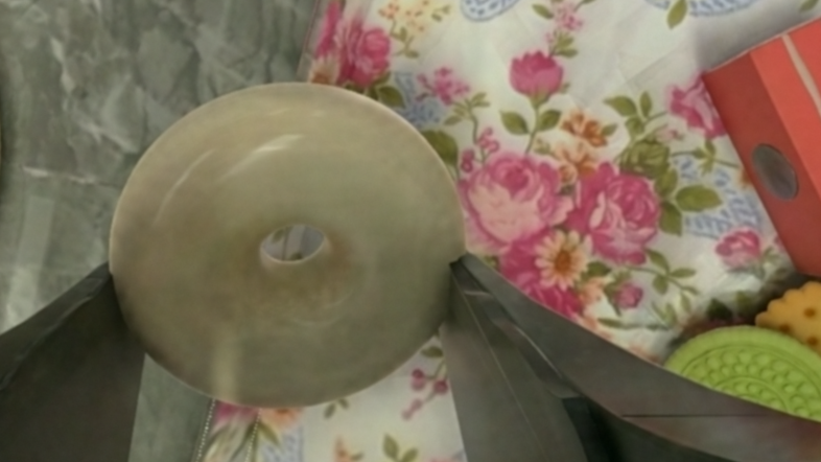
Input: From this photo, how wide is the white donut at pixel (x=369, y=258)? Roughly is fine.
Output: 7cm
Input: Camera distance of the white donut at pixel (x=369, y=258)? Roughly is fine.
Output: 12cm
